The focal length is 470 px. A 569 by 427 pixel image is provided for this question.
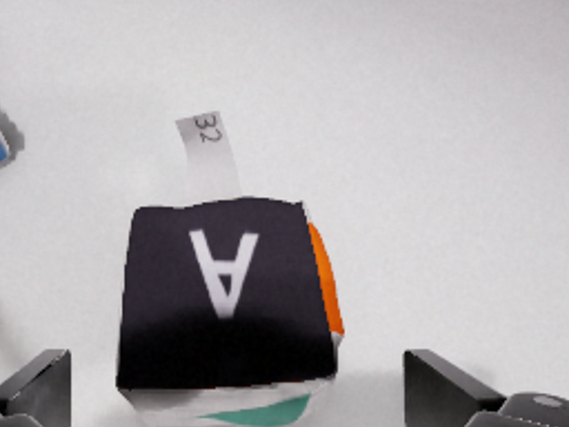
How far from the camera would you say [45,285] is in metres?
0.247

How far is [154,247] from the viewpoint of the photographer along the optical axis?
181mm

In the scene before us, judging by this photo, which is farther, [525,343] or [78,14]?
[78,14]

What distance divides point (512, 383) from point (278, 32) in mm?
295

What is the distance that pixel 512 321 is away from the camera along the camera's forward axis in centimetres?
27.1

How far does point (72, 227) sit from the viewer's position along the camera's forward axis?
10.57 inches

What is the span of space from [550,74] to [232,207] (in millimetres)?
313

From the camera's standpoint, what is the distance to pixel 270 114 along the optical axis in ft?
1.105

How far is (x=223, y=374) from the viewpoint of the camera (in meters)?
0.158

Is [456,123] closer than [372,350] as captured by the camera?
No

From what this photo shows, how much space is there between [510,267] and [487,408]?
8.39 inches

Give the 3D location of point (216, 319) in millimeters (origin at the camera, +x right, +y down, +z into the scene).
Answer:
(-25, 37, 167)

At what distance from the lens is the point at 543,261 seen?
11.57 inches

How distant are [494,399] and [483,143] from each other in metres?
0.275

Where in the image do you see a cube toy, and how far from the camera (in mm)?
[221, 336], 164 mm

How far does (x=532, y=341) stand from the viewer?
266 mm

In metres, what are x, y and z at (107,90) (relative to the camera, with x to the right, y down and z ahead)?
(-0.134, -0.093, 0.335)

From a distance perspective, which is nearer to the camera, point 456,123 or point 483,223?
point 483,223
